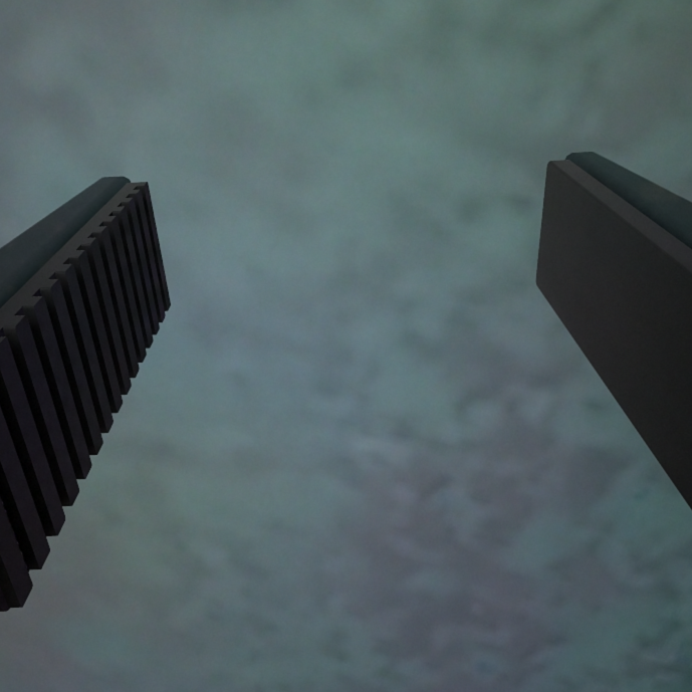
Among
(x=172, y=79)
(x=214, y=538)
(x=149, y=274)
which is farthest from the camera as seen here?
(x=214, y=538)

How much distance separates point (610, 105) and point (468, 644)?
0.174 m

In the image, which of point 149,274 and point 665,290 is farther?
point 149,274

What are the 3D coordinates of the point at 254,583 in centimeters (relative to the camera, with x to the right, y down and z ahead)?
(-3.3, 8.5, 23.9)

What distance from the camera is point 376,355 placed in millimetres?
193

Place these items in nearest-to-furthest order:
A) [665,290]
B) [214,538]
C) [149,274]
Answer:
[665,290] < [149,274] < [214,538]

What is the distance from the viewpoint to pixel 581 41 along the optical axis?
152 millimetres

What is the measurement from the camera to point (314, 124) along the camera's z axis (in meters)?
0.171

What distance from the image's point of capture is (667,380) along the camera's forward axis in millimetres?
66

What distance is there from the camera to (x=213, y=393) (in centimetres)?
21.1

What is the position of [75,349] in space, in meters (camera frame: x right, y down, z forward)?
(-0.028, 0.000, 0.071)

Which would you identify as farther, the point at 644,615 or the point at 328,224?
the point at 644,615

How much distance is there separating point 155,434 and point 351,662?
0.110m

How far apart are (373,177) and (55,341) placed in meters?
0.121

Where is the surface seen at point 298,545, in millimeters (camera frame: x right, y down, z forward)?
(-16, 68, 228)

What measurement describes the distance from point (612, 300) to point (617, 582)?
0.516 ft

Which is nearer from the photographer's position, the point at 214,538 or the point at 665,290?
the point at 665,290

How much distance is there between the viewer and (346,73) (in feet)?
0.542

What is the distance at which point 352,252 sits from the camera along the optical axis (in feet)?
0.600

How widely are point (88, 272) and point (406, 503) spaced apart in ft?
0.509

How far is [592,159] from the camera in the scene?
3.80 inches

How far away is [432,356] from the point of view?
0.622 ft

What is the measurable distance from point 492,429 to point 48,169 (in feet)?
0.483
